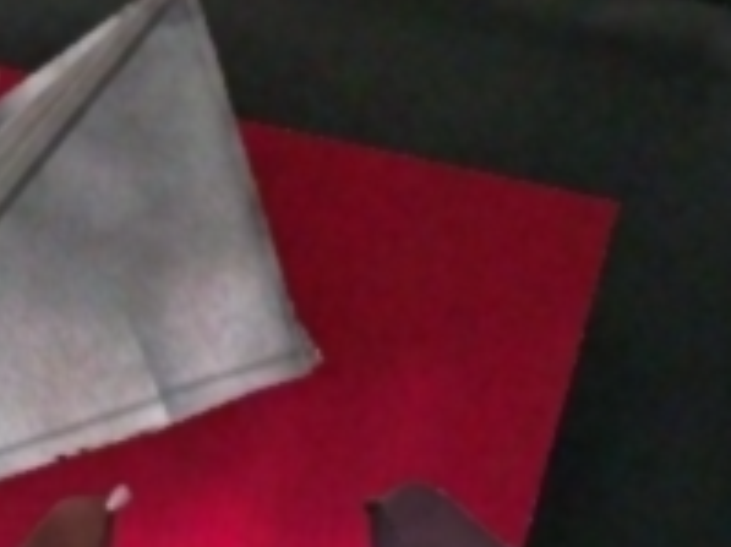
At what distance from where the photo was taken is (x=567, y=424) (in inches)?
14.15

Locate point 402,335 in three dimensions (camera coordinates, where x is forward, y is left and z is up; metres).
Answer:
(0.284, -0.009, -0.016)

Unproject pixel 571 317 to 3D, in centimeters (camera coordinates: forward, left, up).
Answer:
(27.8, -4.9, -1.1)

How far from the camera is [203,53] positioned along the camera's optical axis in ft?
0.684

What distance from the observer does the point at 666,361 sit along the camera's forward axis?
35.6cm

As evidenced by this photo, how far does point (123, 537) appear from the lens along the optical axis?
29.3 centimetres

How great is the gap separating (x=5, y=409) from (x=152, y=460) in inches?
1.75

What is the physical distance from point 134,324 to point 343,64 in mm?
154

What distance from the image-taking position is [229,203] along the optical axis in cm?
22.0

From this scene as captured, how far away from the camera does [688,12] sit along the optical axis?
35.5 cm

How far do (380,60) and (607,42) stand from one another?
71 mm

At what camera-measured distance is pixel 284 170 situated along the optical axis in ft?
0.946

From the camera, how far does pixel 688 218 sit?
14.01 inches

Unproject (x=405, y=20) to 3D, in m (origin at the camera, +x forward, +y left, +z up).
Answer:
(0.368, -0.012, 0.084)

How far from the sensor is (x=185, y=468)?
0.291 m
